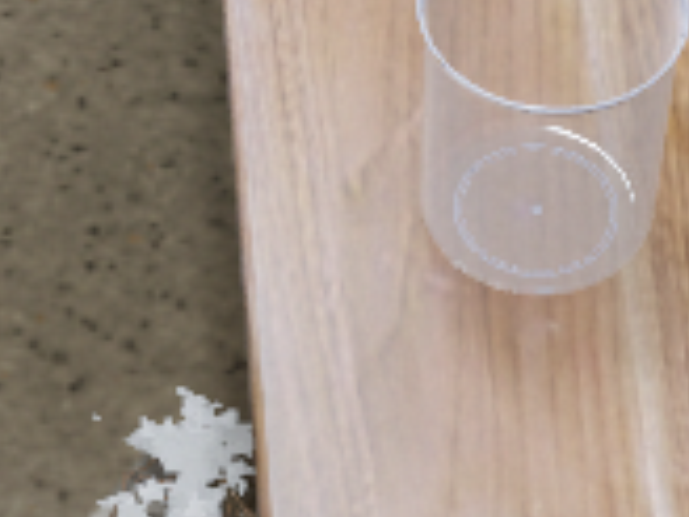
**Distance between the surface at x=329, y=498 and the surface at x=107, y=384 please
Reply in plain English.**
Taking depth into account, the surface at x=329, y=498 and the surface at x=107, y=384 are 1.09 metres apart.

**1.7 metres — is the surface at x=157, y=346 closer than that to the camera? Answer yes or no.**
No.

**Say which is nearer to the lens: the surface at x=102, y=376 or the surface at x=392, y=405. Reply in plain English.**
Between the surface at x=102, y=376 and the surface at x=392, y=405, the lens is nearest to the surface at x=392, y=405.

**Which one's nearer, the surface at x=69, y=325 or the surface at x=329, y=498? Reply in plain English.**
Comparing the surface at x=69, y=325 with the surface at x=329, y=498, the nearer to the camera is the surface at x=329, y=498.

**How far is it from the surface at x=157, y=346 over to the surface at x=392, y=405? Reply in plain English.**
The direct distance between the surface at x=157, y=346 and the surface at x=392, y=405 works out to 1.08 metres.

